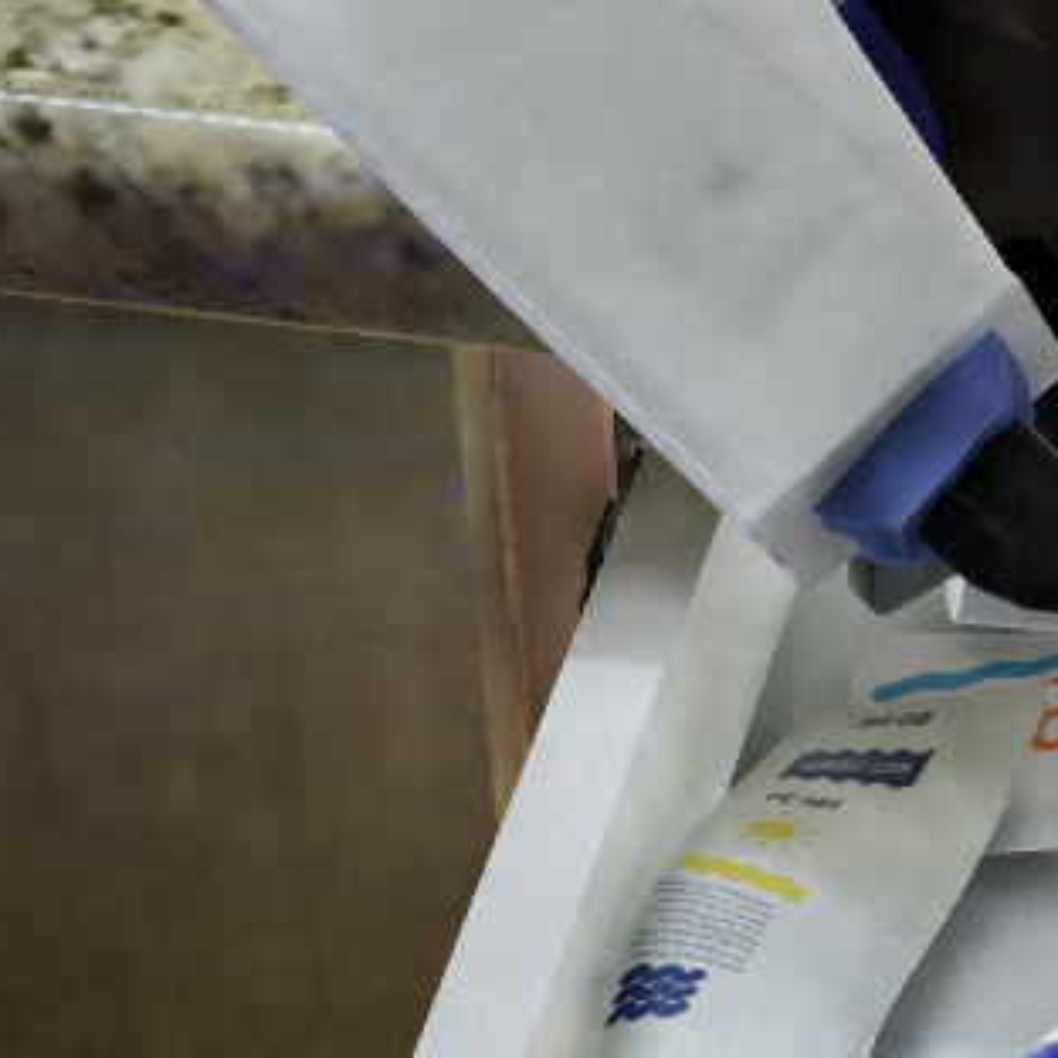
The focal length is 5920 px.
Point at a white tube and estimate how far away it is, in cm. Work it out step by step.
Location: (764, 937)
Edges: (664, 858), (915, 968)
Apparent span = sqrt((915 - 664)**2 + (968 - 858)**2) = 274 px
Actual span ~ 4.3 cm
Distance = focal length * actual span / apparent span = 5920 * 4.3 / 274 = 92.9 cm
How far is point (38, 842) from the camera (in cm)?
104.3
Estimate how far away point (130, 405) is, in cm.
97.1
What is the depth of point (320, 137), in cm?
89.9
